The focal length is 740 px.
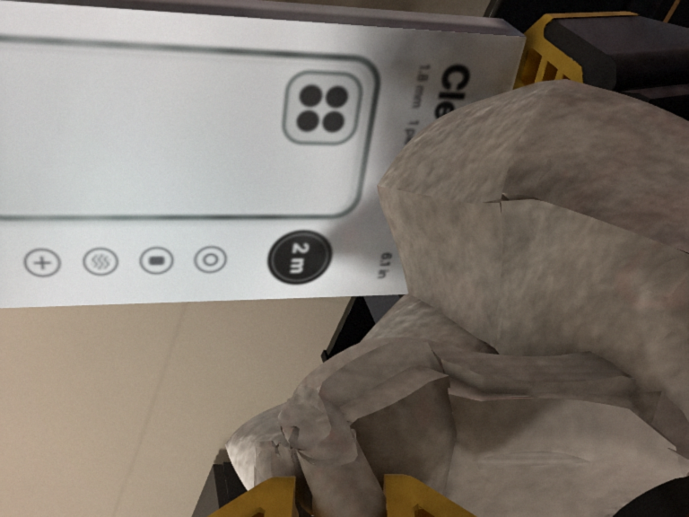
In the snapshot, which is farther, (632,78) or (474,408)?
(632,78)

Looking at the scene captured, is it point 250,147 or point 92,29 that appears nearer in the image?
point 92,29

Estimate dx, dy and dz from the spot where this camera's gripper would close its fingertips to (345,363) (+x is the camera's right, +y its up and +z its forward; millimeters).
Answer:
(1, 18, 5)

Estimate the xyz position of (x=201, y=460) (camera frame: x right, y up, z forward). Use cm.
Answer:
(-27.6, -39.0, 143.7)

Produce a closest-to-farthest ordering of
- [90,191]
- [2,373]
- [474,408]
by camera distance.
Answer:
[474,408] < [90,191] < [2,373]

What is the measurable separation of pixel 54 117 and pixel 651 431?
155 millimetres

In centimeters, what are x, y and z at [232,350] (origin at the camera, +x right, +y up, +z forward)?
(-19.4, -16.0, 129.3)

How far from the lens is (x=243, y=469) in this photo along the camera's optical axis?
16.4cm

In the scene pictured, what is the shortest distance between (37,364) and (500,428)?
121.3 cm

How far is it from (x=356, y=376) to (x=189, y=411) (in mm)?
1293

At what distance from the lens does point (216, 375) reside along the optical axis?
131.7 cm

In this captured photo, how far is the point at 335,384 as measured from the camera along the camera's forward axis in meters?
0.12

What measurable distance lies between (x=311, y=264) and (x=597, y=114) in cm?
11.4

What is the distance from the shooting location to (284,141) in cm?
20.9

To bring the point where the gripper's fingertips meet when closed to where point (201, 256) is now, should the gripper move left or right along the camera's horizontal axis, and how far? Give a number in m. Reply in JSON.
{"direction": "left", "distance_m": 0.042}

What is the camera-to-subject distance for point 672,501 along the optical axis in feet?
3.07

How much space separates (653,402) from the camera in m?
0.12

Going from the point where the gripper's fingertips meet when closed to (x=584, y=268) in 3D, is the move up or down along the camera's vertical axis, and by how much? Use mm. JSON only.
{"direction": "up", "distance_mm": 33}

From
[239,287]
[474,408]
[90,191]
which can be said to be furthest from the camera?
[239,287]

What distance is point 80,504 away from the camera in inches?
56.02

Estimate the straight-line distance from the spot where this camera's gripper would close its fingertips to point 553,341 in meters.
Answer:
0.05

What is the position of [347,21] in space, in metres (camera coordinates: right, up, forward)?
(0.001, 0.063, 0.196)

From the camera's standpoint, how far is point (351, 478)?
0.10 meters

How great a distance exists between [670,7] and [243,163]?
1.05m

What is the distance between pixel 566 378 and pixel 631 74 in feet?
0.29

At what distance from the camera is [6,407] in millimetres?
1239

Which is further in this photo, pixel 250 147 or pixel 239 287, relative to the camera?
pixel 239 287
